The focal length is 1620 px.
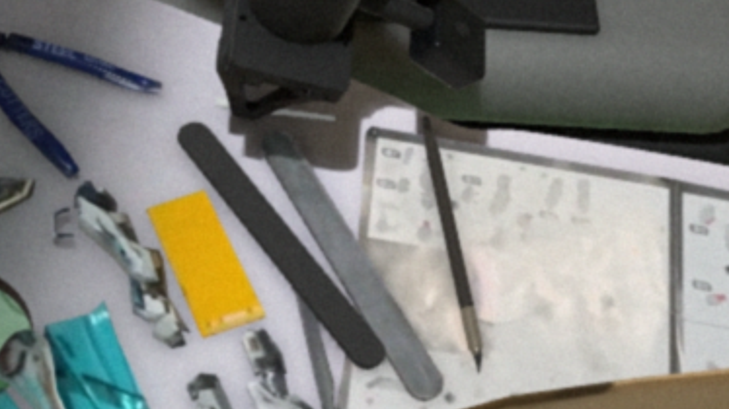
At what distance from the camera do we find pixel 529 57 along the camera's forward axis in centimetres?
116.2

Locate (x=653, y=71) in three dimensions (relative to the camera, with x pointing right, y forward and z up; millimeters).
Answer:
(210, 1179, 97)

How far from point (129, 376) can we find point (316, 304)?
109 millimetres

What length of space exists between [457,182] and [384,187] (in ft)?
0.14

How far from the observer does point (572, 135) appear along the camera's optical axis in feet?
4.05

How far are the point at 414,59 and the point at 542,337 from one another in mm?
172

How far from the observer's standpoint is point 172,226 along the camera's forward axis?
2.946 feet

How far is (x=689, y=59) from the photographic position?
1184 millimetres

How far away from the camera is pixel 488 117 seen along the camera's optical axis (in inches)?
47.05

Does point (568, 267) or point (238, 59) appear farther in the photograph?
point (568, 267)

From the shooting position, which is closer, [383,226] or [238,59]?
[238,59]

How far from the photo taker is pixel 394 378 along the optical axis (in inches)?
34.51

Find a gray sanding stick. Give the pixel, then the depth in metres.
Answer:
(297,185), 0.923 metres

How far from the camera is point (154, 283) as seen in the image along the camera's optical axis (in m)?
0.87

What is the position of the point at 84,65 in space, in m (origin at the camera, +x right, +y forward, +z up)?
(-0.162, 0.936, 0.081)

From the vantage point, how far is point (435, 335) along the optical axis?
0.89 m

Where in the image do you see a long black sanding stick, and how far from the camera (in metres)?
(301,267), 0.895 metres

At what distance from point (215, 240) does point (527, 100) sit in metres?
0.36
